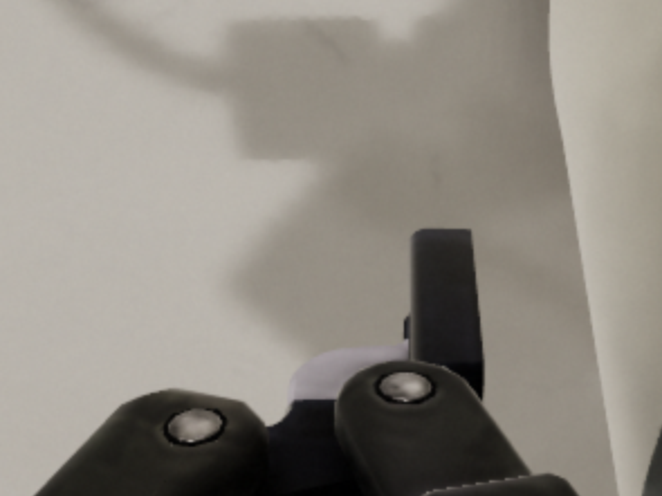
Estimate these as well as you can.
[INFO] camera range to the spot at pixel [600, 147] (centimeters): 18
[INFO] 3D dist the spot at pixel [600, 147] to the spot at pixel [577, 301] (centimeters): 12
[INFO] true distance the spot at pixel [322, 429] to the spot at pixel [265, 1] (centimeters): 13
